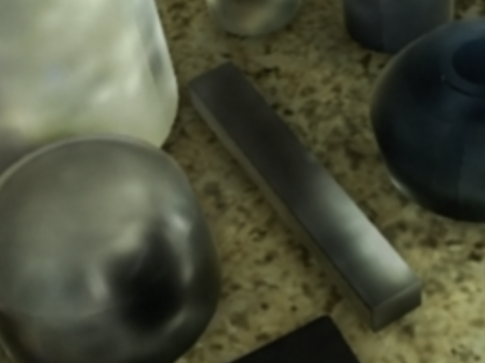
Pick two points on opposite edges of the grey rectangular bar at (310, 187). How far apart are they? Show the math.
Real size ~ 3.4 cm
Edges: (279, 213), (329, 173)
Size in the image = sqrt((329 - 279)**2 + (213 - 173)**2) = 64 px
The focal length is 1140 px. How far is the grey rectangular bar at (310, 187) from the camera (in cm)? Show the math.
Depth = focal length * real size / size in the image = 1140 * 3.4 / 64 = 60.6 cm
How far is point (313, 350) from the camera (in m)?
0.55
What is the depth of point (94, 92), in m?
0.58
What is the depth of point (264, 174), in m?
0.61
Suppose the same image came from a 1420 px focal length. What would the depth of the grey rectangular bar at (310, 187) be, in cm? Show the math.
Depth = focal length * real size / size in the image = 1420 * 3.4 / 64 = 75.4 cm
